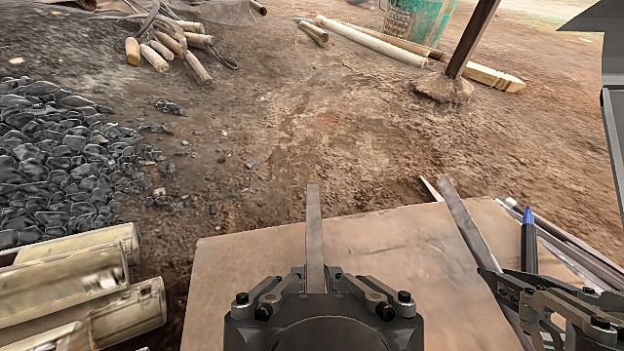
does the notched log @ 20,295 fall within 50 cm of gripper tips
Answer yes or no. yes
